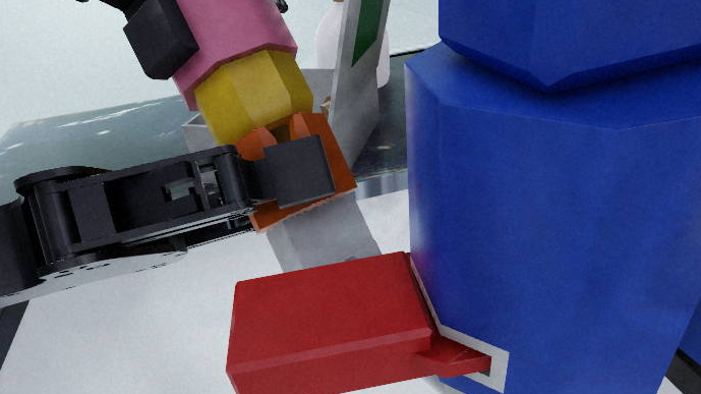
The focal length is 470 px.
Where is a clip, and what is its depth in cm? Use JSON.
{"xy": [343, 311], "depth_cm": 7.9}
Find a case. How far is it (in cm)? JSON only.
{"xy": [357, 114], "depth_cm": 35.6}
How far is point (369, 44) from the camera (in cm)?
33.6
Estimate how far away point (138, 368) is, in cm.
33.3
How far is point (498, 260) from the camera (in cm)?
6.1
